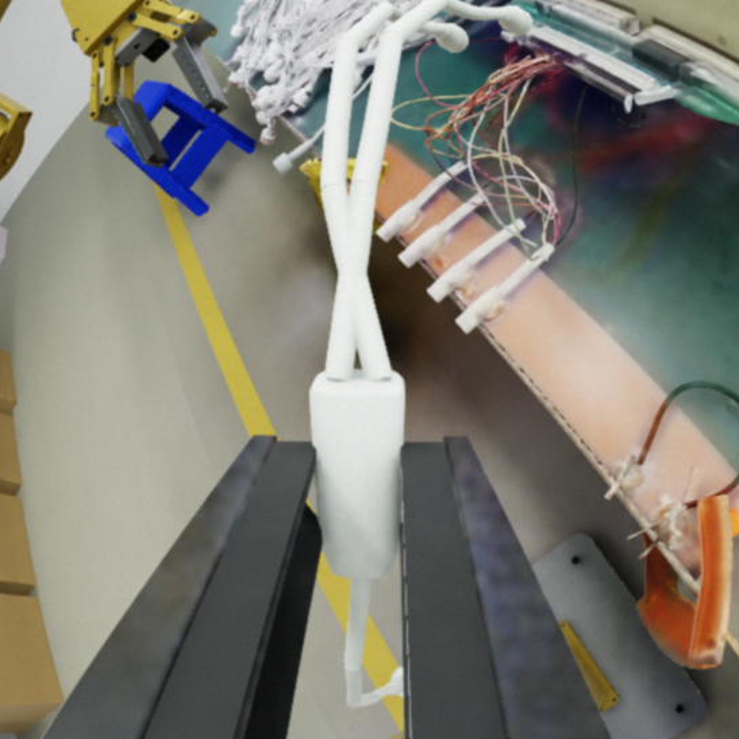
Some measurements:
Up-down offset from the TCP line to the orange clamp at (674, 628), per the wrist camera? 167 millimeters down
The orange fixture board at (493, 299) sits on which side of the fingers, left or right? Right
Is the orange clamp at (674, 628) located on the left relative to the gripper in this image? Nope
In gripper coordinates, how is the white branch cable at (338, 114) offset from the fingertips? 4 millimeters to the left, then 68 millimeters up, then 21 millimeters forward
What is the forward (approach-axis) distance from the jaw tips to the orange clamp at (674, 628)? 117 millimeters
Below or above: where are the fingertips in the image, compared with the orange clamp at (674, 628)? Above
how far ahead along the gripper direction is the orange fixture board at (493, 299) 257 millimeters
